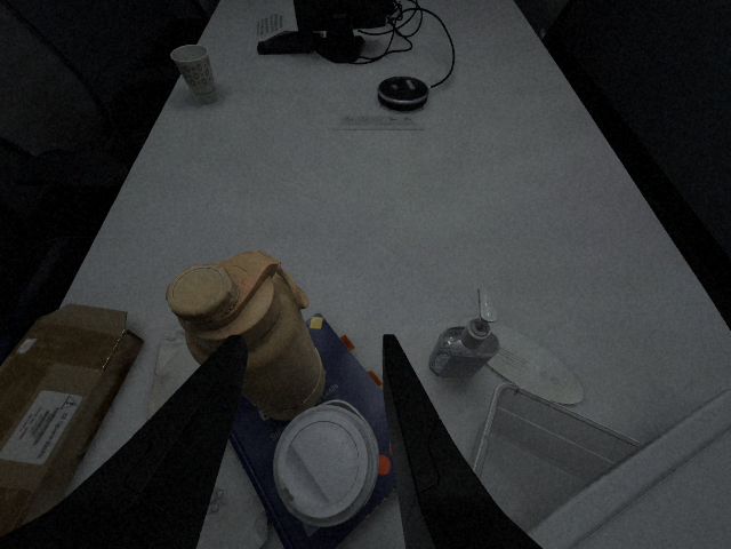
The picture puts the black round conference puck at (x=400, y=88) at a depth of 33.7 inches.
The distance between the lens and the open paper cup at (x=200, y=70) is 31.4 inches.
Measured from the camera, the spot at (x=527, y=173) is 28.7 inches away.
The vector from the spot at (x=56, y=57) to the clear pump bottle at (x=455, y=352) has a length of 59.5 inches.
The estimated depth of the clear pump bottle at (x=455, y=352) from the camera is 15.5 inches.
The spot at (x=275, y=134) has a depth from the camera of 31.6 inches.
